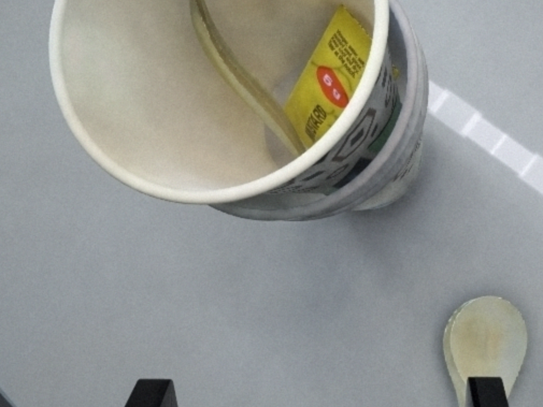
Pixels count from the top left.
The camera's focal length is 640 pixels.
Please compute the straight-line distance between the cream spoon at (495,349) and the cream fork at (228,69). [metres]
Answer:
0.184 metres
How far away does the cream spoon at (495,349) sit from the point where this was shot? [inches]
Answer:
11.4 inches
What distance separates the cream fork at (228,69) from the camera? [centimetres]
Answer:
19.7 centimetres
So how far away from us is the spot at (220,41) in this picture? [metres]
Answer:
0.201 metres
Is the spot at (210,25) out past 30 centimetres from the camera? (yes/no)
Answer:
no
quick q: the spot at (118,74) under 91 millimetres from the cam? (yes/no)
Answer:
no
